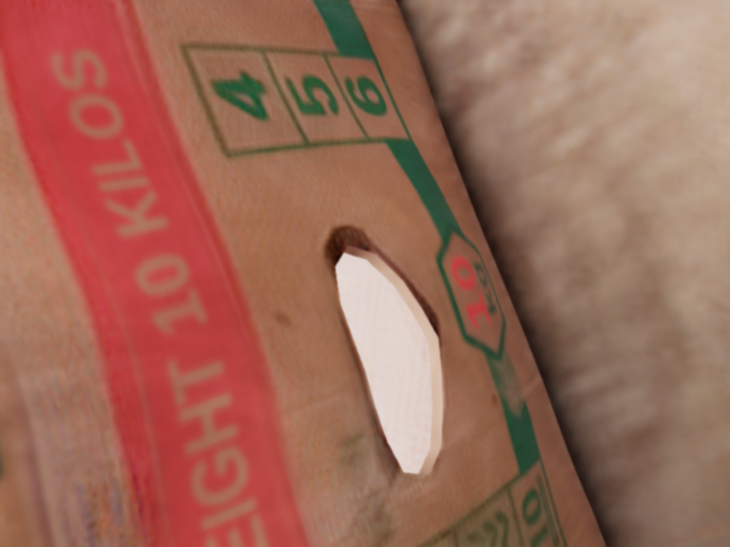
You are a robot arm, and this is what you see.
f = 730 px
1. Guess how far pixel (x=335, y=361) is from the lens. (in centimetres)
Roughly 20.4 cm
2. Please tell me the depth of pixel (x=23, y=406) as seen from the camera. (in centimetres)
Roughly 15.4 cm
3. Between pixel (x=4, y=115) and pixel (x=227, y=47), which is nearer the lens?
Pixel (x=4, y=115)
